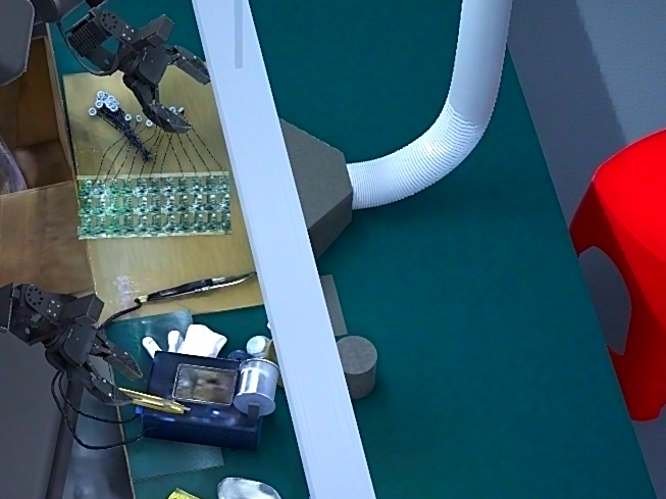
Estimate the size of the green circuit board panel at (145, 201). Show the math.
Physical size ≈ 26.5 cm
Edges: (81, 204), (229, 199)
Size in the image = √((229 - 81)² + (204 - 199)²) = 148 px
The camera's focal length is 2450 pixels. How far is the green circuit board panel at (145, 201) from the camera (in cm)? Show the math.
Depth = focal length × physical size / size in the image = 2450 × 26.5 / 148 = 438.7 cm
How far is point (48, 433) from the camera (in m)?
4.704
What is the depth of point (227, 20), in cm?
287.7
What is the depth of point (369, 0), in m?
4.727
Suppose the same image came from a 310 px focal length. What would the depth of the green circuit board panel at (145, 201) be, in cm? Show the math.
Depth = focal length × physical size / size in the image = 310 × 26.5 / 148 = 55.5 cm
